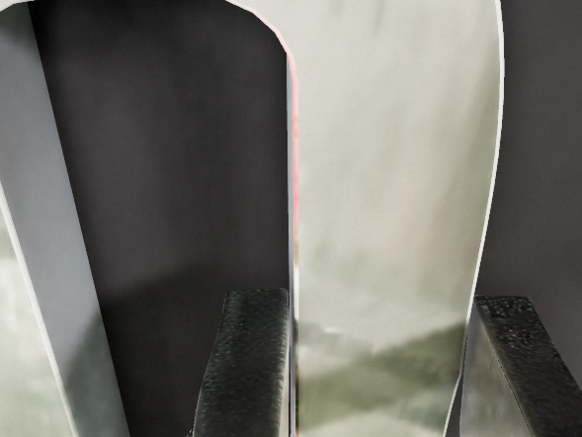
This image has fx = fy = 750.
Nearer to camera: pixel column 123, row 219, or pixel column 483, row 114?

pixel column 483, row 114

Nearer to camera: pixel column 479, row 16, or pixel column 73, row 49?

pixel column 479, row 16

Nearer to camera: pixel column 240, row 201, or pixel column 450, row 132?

pixel column 450, row 132

